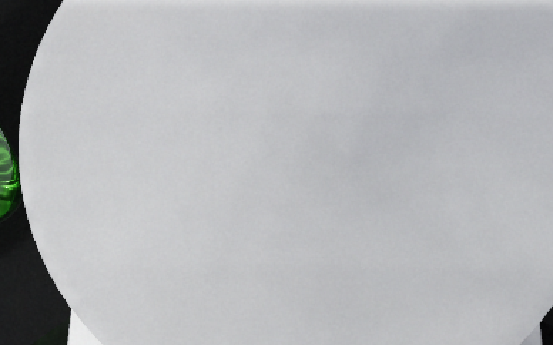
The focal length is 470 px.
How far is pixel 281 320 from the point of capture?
1.13 inches

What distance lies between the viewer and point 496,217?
0.03 metres

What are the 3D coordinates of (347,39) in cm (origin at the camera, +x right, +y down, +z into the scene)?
(0.5, -0.9, 3.2)

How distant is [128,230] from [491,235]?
0.02 metres

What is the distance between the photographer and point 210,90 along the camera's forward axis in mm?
32

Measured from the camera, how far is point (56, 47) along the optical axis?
0.108 ft

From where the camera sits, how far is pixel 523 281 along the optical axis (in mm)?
29

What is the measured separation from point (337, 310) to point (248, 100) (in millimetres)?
15

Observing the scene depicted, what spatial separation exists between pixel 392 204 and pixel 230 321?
12mm

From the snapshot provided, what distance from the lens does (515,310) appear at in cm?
2.8

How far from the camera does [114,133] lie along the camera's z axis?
1.24 inches

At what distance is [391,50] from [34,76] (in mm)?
25

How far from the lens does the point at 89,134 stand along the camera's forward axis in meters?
0.03

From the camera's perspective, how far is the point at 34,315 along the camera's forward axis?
0.507 feet

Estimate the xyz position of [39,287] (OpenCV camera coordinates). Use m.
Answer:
(-0.077, 0.037, 0.156)

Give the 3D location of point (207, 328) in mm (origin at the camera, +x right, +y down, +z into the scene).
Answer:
(-4, 9, 29)
